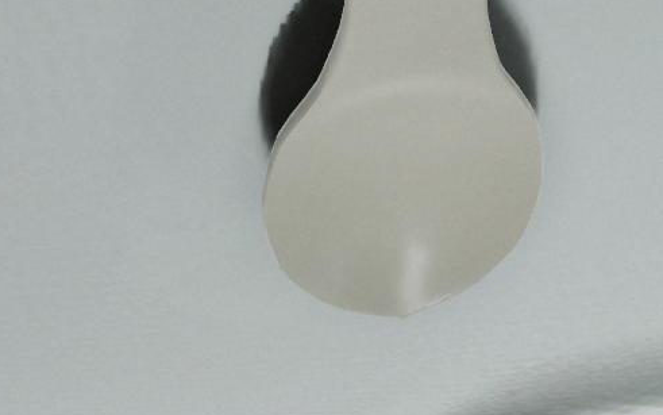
**The spot at 509,344: less than 100 millimeters from camera?**
no

**Answer this for the image: the spot at 118,156 closer to the camera than the spot at 585,18?**
no

**What's the camera depth reading for the beige spoon at 388,171?**
about 187 millimeters

**I want to know how far the spot at 447,154 is from the camera.**
about 182 millimeters

**nearer the camera? the spot at 122,103 or the spot at 214,276**
the spot at 122,103

**Can you tell how far the spot at 311,239 is from the camera?**
about 190 millimeters

